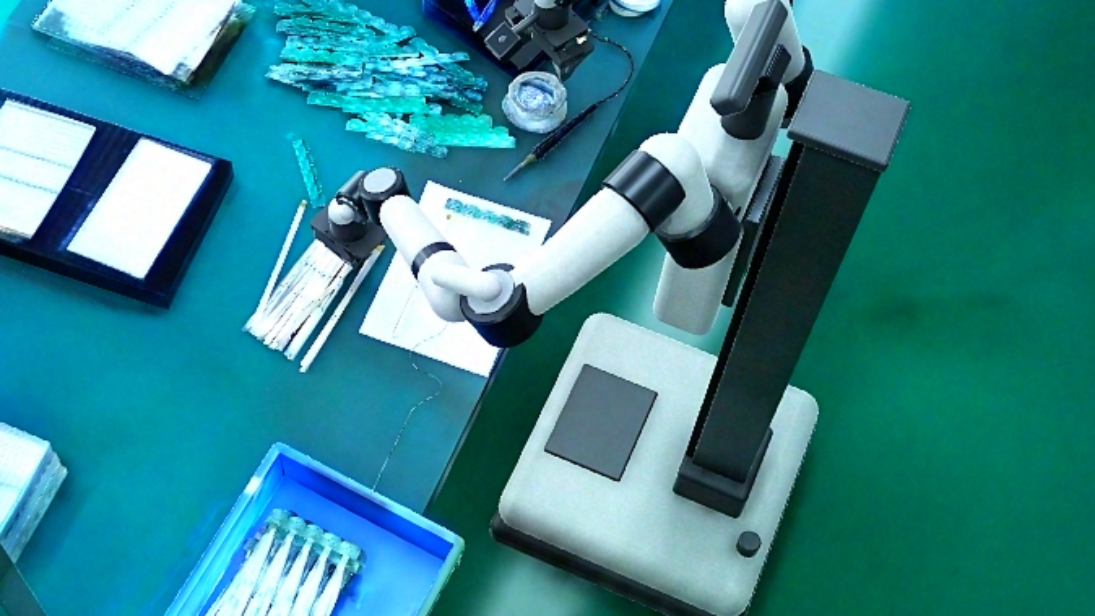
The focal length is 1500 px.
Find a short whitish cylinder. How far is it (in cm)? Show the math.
Pixel: (545, 117)
Edge pixels: (534, 71), (534, 132)
Span in the image = 132 - 71 = 61 px
Actual span: about 10.1 cm
Distance = focal length * actual span / span in the image = 1500 * 10.1 / 61 = 248.4 cm
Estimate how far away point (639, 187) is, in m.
1.791
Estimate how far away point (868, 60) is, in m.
3.481
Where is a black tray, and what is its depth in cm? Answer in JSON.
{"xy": [90, 177], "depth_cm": 229.3}
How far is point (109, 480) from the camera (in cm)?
208.2
